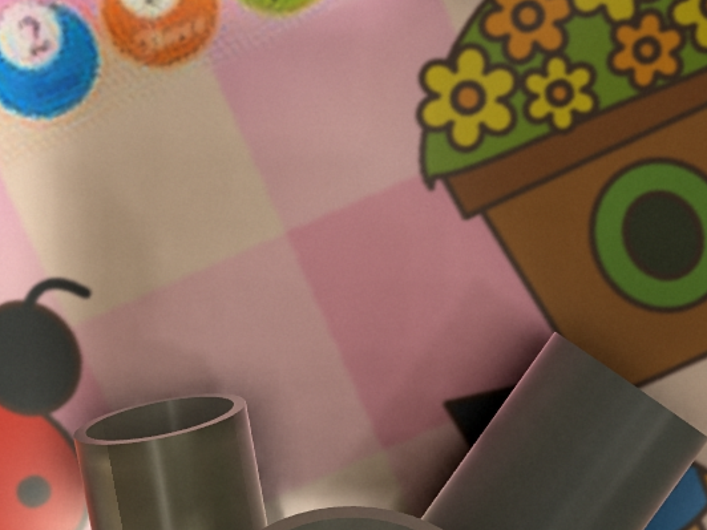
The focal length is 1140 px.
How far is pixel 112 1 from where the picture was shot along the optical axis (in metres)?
0.175

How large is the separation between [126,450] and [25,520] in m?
0.037

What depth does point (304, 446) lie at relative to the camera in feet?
0.607

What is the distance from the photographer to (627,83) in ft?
0.600

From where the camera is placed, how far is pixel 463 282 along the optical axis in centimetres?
18.4

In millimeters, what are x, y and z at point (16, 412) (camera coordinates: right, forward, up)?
(-54, 181, -24)

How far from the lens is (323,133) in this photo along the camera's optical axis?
0.591 ft

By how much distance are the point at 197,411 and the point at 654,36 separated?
0.308ft

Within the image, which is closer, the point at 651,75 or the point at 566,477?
the point at 566,477

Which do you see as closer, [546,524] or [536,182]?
[546,524]

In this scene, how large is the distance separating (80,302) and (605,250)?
85 millimetres

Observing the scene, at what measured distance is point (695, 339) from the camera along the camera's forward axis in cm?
18.8

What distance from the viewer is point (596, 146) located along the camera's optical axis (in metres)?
0.184

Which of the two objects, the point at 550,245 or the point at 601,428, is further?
the point at 550,245

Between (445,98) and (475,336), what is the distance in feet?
0.126

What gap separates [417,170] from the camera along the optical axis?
0.182 m

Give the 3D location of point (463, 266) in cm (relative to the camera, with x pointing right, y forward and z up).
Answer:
(1.8, 18.4, 0.0)

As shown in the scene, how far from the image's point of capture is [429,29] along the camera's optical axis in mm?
180

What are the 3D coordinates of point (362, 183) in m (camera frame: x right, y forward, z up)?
(0.001, 0.181, 0.013)

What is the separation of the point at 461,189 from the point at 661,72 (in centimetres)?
3.7

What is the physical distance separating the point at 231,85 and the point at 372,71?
0.88 inches
